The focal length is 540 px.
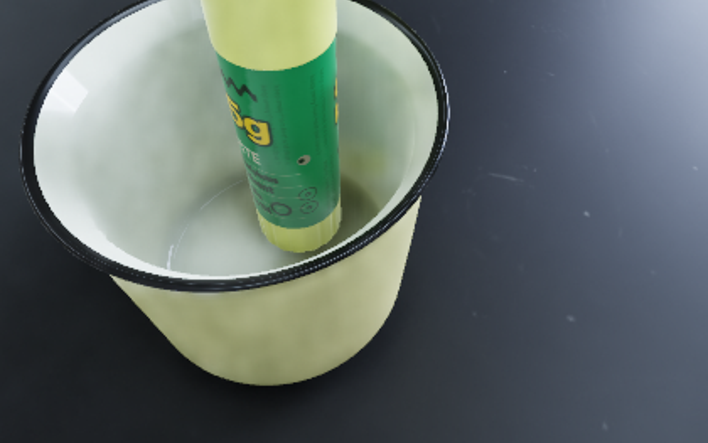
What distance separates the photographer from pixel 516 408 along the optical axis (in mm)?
172

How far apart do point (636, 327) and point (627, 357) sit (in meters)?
0.01

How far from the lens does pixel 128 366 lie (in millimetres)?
178

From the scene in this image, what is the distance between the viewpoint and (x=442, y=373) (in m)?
0.18

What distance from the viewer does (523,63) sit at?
255mm

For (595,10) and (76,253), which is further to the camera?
(595,10)

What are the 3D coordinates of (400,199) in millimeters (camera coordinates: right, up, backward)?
(10, 5, -110)

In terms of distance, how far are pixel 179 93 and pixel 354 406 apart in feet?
0.36

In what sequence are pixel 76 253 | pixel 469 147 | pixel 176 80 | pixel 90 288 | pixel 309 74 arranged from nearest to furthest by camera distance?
pixel 76 253 → pixel 309 74 → pixel 176 80 → pixel 90 288 → pixel 469 147

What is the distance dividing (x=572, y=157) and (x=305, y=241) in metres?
0.12

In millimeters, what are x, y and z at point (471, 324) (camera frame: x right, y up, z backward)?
(40, -34, -186)

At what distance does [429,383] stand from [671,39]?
0.714 ft

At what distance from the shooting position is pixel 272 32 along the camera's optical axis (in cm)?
10.9

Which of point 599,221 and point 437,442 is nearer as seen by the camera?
point 437,442

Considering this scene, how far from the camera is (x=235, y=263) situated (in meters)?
0.19

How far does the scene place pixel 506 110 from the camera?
238mm

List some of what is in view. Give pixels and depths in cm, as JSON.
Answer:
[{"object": "glue stick", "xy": [272, 137], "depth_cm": 13.8}]

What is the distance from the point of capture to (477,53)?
25.9 cm
